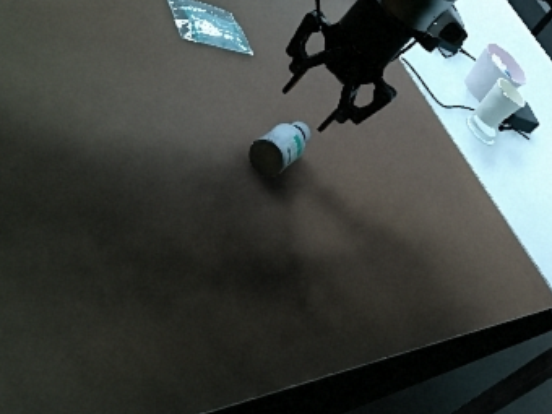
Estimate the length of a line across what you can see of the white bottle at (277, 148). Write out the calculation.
Physical span ≈ 7.8 cm
Endpoints: (253, 168), (300, 129)
Span in pixels = √((300 - 253)² + (168 - 129)²) = 61 px
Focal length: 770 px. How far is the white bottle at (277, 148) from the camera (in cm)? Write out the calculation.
Distance from the camera = focal length × physical span / span in pixels = 770 × 7.8 / 61 = 98.5 cm
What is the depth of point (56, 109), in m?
0.789
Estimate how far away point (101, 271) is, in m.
0.707
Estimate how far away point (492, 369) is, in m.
2.346
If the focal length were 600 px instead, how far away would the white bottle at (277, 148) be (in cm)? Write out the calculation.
Distance from the camera = focal length × physical span / span in pixels = 600 × 7.8 / 61 = 76.7 cm
